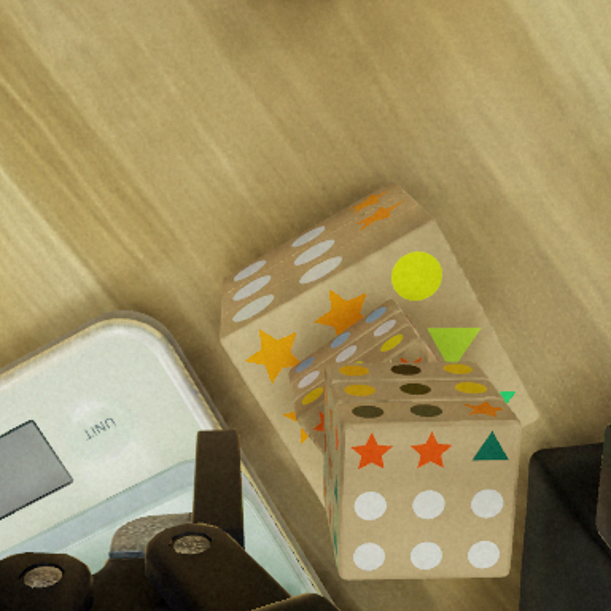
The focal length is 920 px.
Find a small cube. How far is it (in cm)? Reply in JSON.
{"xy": [395, 509], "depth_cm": 15.7}
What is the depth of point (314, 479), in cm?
22.1
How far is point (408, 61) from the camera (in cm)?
24.4
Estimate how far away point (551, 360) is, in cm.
27.0
